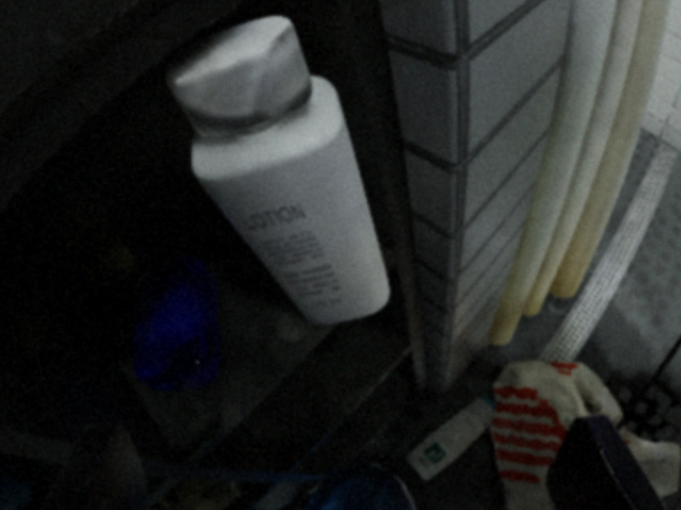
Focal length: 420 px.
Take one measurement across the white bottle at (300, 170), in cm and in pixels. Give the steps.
Physical span ≈ 6.5 cm
Endpoints: (211, 198), (354, 154)
Span in pixels = √((354 - 211)² + (198 - 154)²) = 150 px
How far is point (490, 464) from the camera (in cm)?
75.9
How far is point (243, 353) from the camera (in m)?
0.325
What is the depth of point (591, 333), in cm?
81.7
